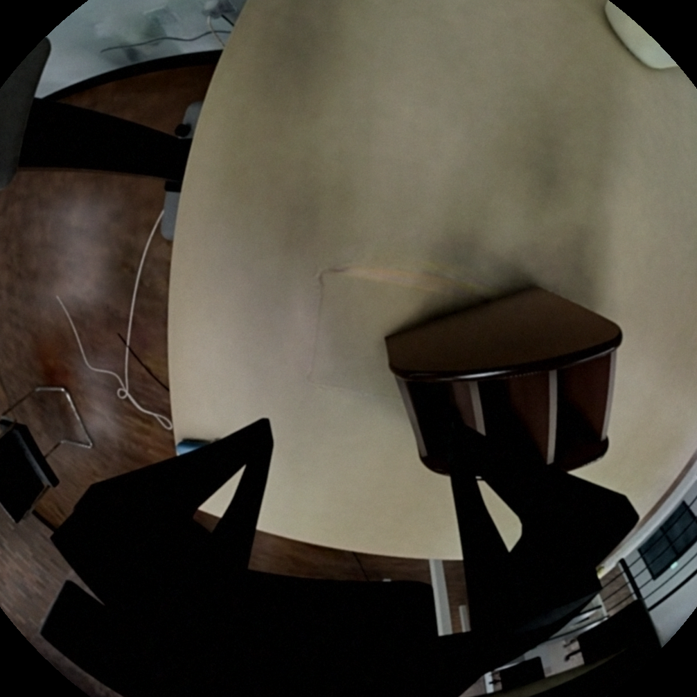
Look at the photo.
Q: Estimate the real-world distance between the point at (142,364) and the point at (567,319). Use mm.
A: Approx. 1529 mm
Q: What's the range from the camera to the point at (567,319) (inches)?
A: Approx. 6.5 in
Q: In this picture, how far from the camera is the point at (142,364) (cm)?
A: Approx. 119.1 cm
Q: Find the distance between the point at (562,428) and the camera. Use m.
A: Approx. 0.197 m
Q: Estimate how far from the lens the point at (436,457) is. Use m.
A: Approx. 0.235 m
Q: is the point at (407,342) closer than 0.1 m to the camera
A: Nope
